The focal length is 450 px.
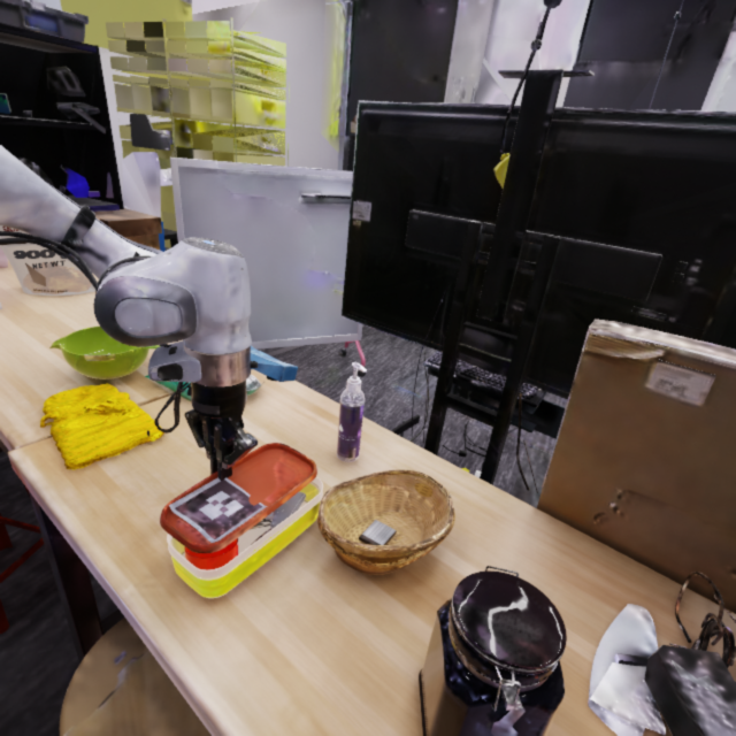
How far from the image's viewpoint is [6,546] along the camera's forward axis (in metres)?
1.766

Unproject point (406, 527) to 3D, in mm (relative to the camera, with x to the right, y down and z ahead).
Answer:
(64, 263, 749)

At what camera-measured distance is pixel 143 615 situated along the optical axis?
59.1 centimetres

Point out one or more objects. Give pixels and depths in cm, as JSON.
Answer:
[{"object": "large dark jar", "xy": [513, 637], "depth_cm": 42.0}, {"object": "wicker basket", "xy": [358, 562], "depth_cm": 62.8}, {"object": "yellow cloth", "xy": [107, 432], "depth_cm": 90.9}, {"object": "red food tub lid", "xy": [247, 493], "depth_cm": 67.9}, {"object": "brown woven basket", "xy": [421, 518], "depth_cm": 76.4}]

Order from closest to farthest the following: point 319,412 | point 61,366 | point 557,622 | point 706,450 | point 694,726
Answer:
1. point 557,622
2. point 694,726
3. point 706,450
4. point 319,412
5. point 61,366

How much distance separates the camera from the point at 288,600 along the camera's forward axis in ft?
2.065

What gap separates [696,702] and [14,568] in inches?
73.26

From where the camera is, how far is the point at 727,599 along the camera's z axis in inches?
27.11

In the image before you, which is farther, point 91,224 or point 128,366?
point 128,366

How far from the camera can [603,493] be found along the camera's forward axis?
2.460ft

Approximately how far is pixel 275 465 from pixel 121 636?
19.59 inches

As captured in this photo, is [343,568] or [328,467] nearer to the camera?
[343,568]

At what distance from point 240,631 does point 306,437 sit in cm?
43.9

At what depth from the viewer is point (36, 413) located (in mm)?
962

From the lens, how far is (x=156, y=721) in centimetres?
75.8

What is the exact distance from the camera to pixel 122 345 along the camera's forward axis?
1.201 m

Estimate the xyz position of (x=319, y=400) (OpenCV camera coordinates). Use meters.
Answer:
(-0.121, 0.081, 1.123)

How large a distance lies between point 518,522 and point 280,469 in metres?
0.431
